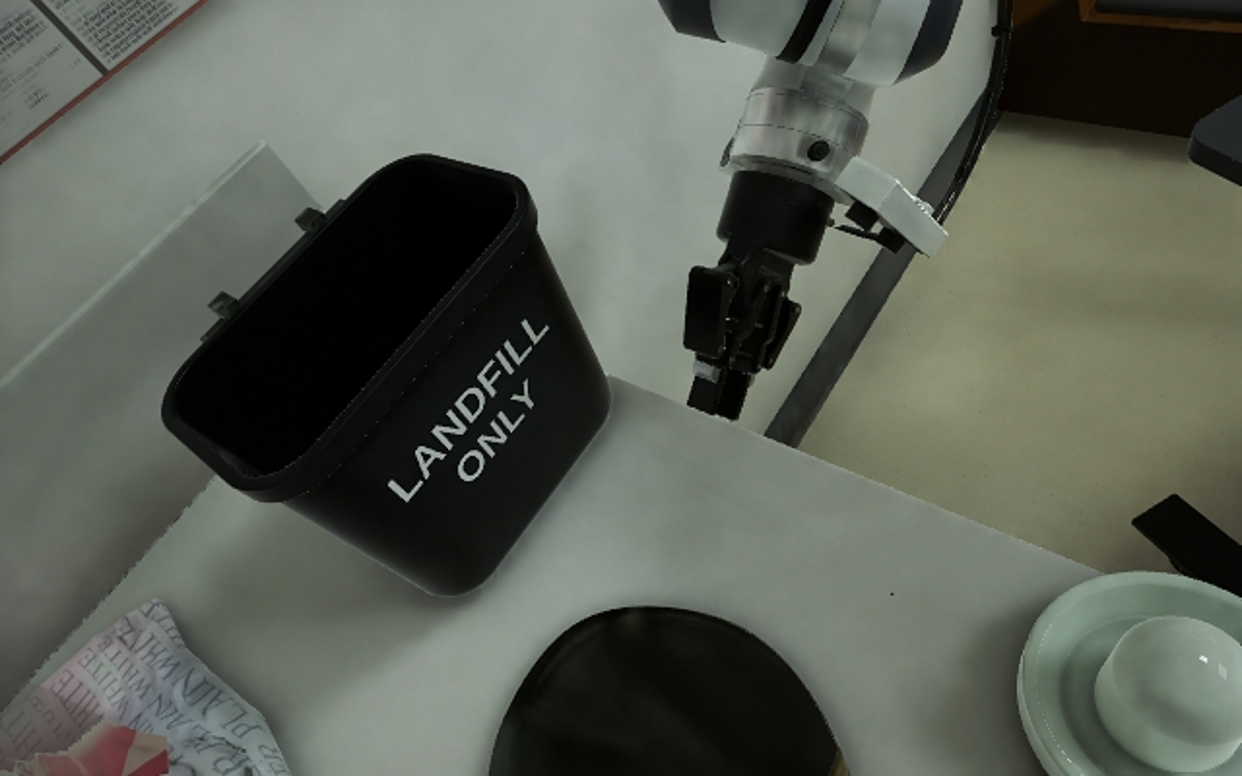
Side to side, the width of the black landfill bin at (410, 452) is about 194 mm.
